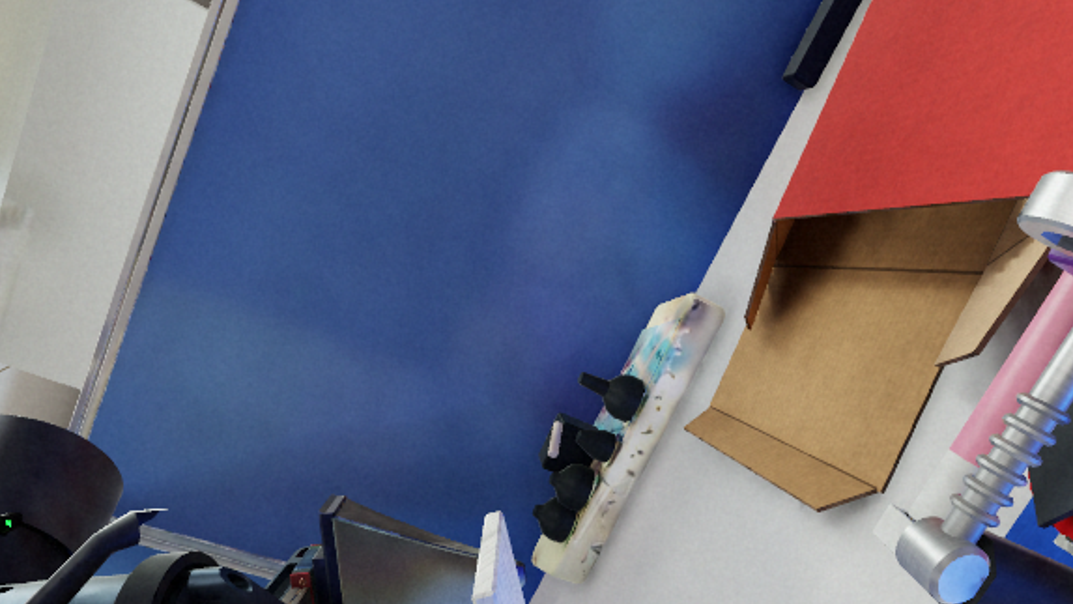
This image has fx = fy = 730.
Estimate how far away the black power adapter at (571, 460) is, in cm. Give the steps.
True span ≈ 9.8 cm
Edge pixels: (539, 525), (589, 424)
Span in the image = √((589 − 539)² + (525 − 424)²) = 113 px
Distance from the camera = focal length × true span / span in the image = 730 × 9.8 / 113 = 63.3 cm
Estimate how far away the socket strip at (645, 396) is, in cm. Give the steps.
True span ≈ 27.6 cm
Edge pixels: (550, 575), (699, 295)
Span in the image = √((699 − 550)² + (575 − 295)²) = 317 px
Distance from the camera = focal length × true span / span in the image = 730 × 27.6 / 317 = 63.6 cm
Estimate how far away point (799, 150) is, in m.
0.60
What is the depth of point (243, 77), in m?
0.55
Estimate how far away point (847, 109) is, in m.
0.41
